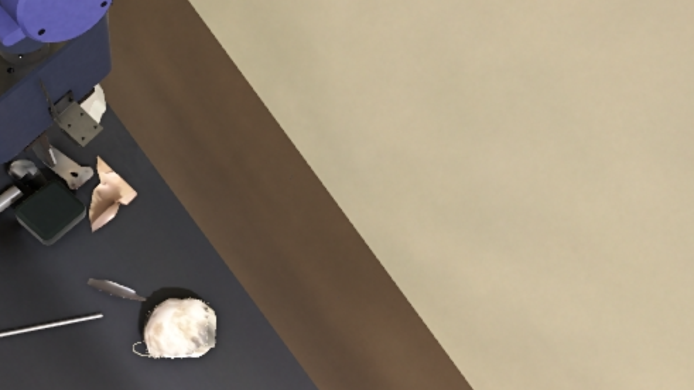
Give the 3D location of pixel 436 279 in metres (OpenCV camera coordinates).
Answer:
(0.083, 0.079, 0.508)

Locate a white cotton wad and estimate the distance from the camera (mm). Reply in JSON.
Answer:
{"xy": [170, 331], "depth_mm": 572}

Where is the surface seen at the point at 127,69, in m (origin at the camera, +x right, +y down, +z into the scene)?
(-0.323, -0.184, 0.790)

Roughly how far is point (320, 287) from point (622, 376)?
38.9 centimetres

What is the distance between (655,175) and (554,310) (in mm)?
149

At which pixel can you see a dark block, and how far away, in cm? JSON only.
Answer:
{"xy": [43, 215], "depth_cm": 55.5}

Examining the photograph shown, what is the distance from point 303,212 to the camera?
63.0 centimetres

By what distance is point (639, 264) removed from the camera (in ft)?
1.125

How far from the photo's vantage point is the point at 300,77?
49.4cm

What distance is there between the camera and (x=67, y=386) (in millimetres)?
544

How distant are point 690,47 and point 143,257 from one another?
55.1 cm

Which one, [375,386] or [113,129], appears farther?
[375,386]

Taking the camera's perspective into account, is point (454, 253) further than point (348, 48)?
Yes

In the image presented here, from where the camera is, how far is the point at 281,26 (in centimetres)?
47.4

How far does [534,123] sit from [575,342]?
18.6 centimetres

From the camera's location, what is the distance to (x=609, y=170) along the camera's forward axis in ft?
1.063

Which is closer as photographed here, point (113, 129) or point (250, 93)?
point (250, 93)

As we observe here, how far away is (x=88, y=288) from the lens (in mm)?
581

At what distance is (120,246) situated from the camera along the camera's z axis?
2.000ft
